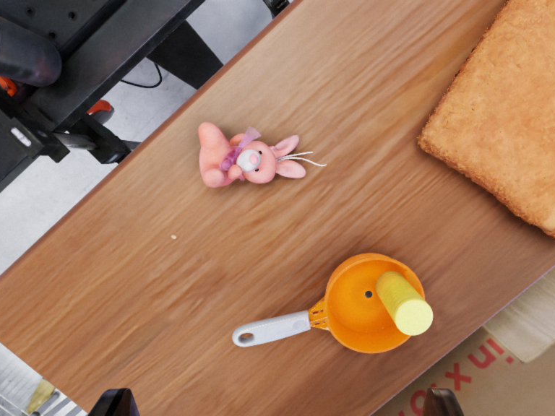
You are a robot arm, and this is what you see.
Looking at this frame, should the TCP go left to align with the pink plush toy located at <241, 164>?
yes
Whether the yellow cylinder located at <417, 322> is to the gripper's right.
yes
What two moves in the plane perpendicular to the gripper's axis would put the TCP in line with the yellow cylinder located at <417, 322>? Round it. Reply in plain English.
Aligning the claw with the yellow cylinder located at <417, 322> in gripper coordinates takes 3 inches right and 3 inches down.
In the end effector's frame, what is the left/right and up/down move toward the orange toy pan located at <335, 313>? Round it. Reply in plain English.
In the tool frame, pointing the fingers straight at the orange toy pan located at <335, 313> calls for a shift of 1 inch right and 4 inches down.
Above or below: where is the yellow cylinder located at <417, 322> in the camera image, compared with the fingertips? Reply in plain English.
In the camera image, the yellow cylinder located at <417, 322> is above the fingertips.
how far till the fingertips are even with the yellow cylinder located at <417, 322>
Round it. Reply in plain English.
For the fingertips to be even with the yellow cylinder located at <417, 322>, the arm must advance 4 inches.
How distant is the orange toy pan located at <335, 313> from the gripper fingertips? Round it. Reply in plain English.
The orange toy pan located at <335, 313> lies roughly 8 inches from the fingertips.
